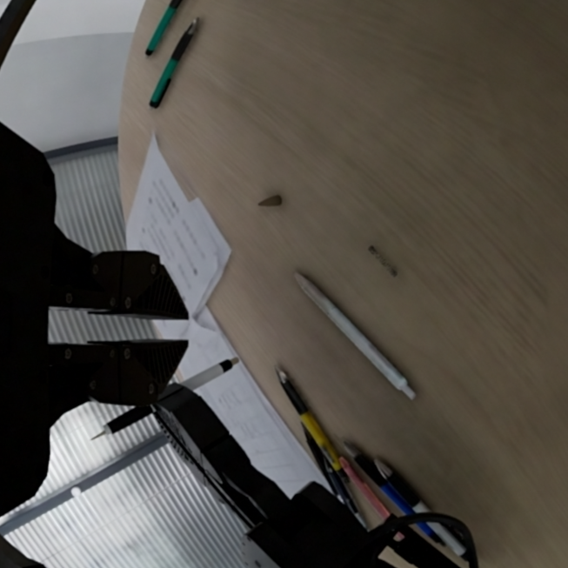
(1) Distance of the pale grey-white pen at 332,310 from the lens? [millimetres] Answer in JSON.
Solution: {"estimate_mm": 278}
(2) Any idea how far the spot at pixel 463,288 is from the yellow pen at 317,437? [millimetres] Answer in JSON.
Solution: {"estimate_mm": 224}
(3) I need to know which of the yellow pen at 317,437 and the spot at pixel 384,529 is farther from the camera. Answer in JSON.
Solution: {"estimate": "yellow pen at 317,437"}
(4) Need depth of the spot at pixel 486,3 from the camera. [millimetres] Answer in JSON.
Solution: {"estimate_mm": 130}
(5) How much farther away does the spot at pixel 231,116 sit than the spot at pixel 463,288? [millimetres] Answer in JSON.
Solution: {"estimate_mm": 107}
